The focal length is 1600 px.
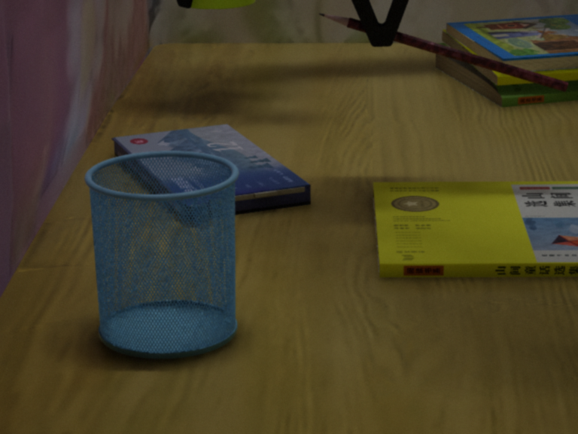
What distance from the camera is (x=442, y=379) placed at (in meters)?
0.900

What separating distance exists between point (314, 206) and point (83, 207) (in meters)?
0.173

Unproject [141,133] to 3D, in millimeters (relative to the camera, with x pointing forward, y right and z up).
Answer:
(1389, -129, 72)

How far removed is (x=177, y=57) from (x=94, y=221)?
2.468ft

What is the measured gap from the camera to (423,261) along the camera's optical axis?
105.2cm

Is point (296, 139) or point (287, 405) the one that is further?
point (296, 139)

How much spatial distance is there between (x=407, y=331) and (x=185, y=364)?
0.139 meters

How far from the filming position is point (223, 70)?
1.606 metres

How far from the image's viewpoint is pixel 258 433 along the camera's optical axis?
83.9 cm

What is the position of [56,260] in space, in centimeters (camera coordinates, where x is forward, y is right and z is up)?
(109.2, -15.9, -3.0)

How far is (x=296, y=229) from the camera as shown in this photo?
1145 millimetres

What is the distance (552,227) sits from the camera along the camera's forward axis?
1111 millimetres

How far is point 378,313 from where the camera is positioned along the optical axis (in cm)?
99.4

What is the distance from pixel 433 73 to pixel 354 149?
0.277 metres

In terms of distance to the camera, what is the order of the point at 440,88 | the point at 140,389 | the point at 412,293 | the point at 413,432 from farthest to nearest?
the point at 440,88
the point at 412,293
the point at 140,389
the point at 413,432

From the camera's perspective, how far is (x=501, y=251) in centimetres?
106.8

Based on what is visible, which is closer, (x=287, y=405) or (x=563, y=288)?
(x=287, y=405)
